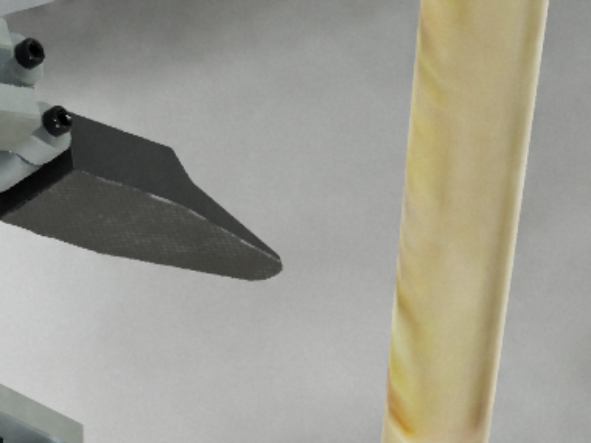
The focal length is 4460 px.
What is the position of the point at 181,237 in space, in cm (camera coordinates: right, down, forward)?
(-2.1, 0.3, 80.8)

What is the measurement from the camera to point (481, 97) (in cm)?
69.4

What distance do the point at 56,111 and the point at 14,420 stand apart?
0.234 feet

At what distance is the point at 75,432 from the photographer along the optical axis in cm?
73.7

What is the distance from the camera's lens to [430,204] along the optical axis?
0.728 meters

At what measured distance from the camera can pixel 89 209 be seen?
2.606ft

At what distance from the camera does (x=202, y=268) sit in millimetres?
820

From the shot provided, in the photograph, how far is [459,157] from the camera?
71.1cm

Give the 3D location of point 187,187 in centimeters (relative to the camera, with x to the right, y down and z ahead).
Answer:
(-1.9, -0.6, 80.4)

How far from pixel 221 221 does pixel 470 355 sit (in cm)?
6.2

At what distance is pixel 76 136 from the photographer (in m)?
0.786

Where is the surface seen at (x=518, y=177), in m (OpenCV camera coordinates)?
(0.036, -0.007, 0.726)

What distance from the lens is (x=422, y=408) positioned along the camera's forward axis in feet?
2.594

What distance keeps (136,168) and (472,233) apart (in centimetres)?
8.4

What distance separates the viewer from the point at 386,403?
2.650 ft
